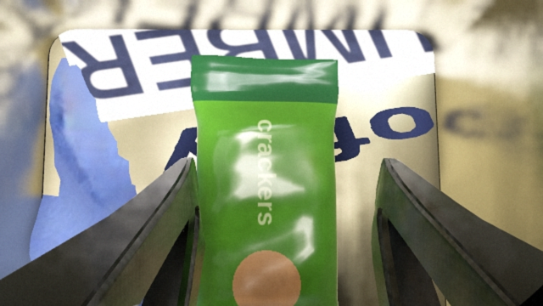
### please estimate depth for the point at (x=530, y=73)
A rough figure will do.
0.09 m

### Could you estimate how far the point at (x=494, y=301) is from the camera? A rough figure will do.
0.05 m

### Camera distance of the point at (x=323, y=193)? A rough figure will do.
0.12 m

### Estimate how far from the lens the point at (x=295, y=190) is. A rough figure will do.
0.12 m

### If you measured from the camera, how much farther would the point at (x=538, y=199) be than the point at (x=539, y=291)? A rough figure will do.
0.08 m

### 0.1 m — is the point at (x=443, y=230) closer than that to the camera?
yes

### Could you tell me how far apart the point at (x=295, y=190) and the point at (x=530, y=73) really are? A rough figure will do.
0.06 m

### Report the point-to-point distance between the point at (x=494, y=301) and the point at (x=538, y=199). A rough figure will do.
0.05 m

